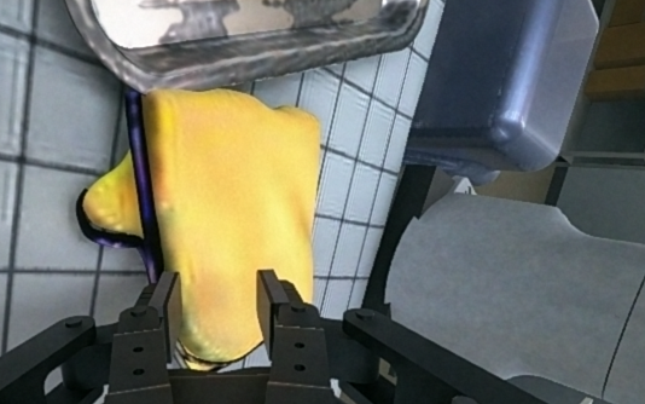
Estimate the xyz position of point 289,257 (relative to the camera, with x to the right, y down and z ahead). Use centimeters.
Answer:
(-2.4, 3.3, 22.1)

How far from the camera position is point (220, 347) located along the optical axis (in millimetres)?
183

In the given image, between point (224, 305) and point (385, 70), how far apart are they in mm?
228

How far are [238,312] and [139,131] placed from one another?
4.07 inches

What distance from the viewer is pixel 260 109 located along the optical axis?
0.202 metres

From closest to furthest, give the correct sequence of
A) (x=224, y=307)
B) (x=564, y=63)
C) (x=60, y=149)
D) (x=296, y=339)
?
(x=296, y=339), (x=60, y=149), (x=224, y=307), (x=564, y=63)

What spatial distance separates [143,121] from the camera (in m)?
0.151

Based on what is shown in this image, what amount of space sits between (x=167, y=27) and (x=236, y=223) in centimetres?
9.8

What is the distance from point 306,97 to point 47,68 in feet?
0.519

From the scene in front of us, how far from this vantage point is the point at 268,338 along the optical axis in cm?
12.4

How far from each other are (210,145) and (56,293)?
101mm

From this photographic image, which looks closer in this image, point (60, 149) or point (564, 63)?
point (60, 149)

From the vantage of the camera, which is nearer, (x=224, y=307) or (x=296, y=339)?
(x=296, y=339)

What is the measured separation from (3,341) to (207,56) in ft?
0.533

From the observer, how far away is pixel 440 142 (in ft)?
1.751

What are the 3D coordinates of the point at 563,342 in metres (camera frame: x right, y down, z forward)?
(0.147, 0.097, 0.294)

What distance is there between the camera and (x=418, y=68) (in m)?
0.366

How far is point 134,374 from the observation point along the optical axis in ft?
0.220

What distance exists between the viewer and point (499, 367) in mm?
330

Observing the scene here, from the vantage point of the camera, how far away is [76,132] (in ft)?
0.483

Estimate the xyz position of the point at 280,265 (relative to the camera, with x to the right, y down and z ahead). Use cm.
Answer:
(-2.8, 3.7, 21.2)

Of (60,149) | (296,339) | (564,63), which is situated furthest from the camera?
(564,63)
